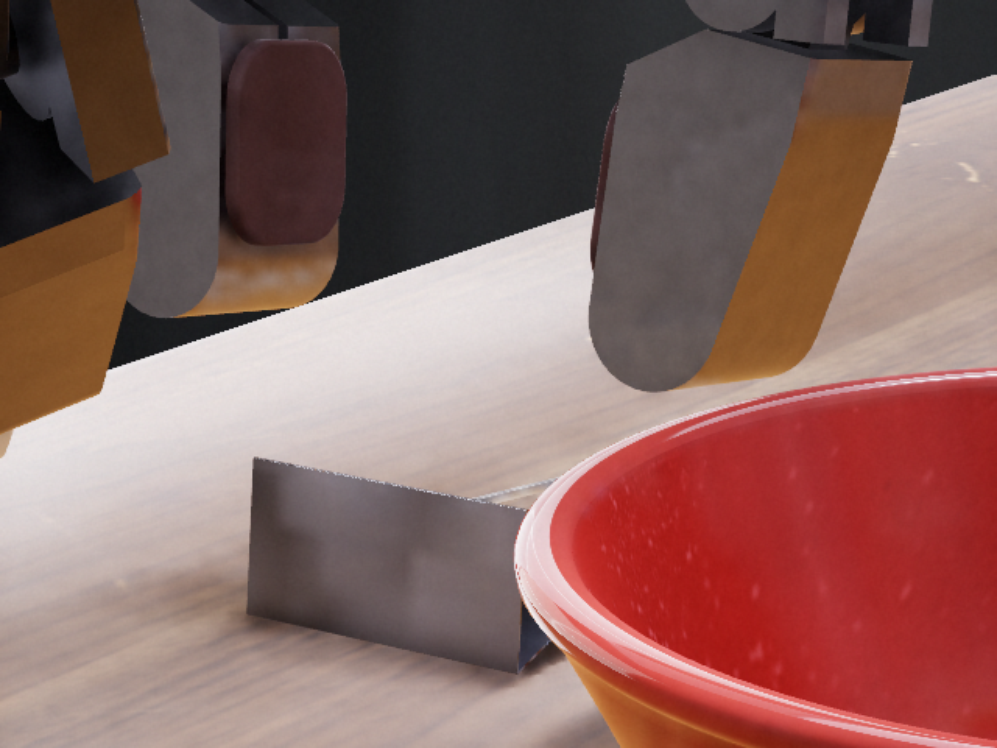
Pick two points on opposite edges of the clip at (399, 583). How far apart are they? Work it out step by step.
Real span ≈ 2.5 cm
Opposite edges: (395, 646), (406, 486)
Span in the image = sqrt((406 - 395)^2 + (646 - 486)^2) = 160 px
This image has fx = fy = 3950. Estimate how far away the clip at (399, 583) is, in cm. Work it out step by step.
Depth = focal length * real span / span in the image = 3950 * 2.5 / 160 = 61.7 cm
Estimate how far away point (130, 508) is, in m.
0.669
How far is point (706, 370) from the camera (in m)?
0.557
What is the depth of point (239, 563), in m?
0.640
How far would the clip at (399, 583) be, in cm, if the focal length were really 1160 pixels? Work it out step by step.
Depth = focal length * real span / span in the image = 1160 * 2.5 / 160 = 18.1 cm
